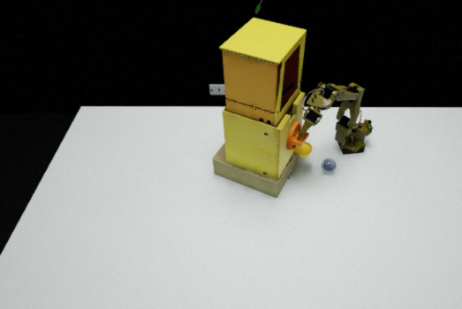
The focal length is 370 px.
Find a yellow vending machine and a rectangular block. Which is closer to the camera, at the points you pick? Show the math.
Yellow vending machine: pixel (268, 116), depth ≈ 98.7 cm
Rectangular block: pixel (231, 173), depth ≈ 119.0 cm
Compare the depths: 98.7 < 119.0
Answer: yellow vending machine
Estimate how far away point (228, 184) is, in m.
1.205
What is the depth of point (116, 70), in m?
2.373
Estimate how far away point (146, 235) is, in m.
1.056
